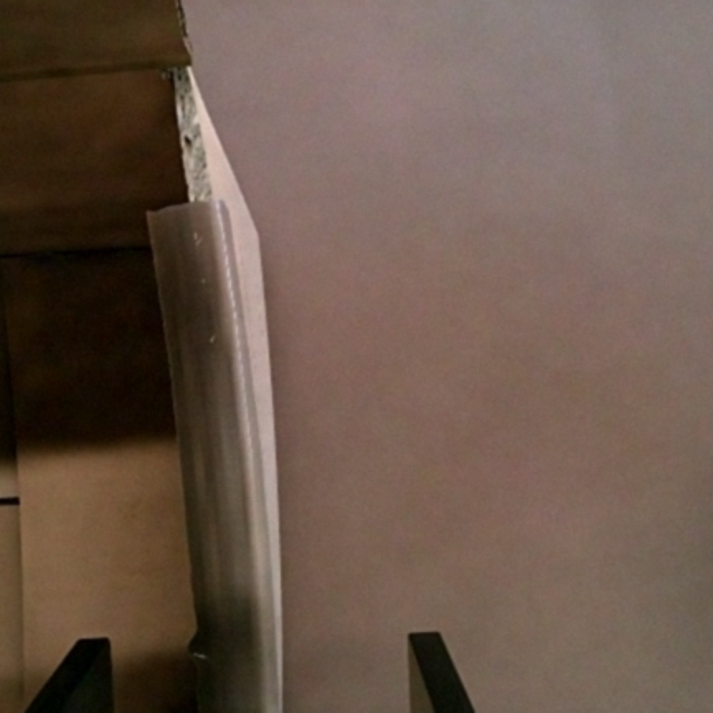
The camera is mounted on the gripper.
Query: Tell me how much farther the gripper must advance to line up with the spot at (327, 210). Measure in centimetres.
Result: 16.4
Query: How far left or right should I steer the arm to line up with the spot at (327, 210), in centimetres?
Result: 1.8 to the right
